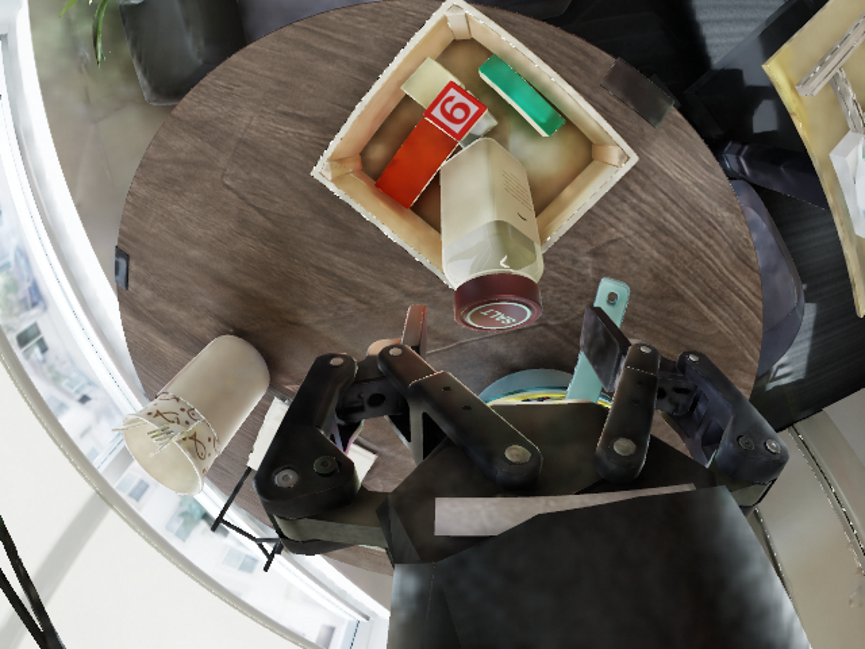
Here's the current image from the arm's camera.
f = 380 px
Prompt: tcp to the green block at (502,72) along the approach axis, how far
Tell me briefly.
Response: Around 0.072 metres to go.

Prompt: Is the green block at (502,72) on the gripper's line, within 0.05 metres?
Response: no

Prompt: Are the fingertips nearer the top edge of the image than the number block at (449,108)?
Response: No.

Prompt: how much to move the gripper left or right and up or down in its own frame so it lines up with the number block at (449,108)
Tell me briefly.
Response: Shift 0.025 metres left and 0.095 metres up.

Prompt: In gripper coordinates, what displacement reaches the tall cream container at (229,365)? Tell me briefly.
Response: Go 0.220 metres left, 0.100 metres down and 0.099 metres forward.

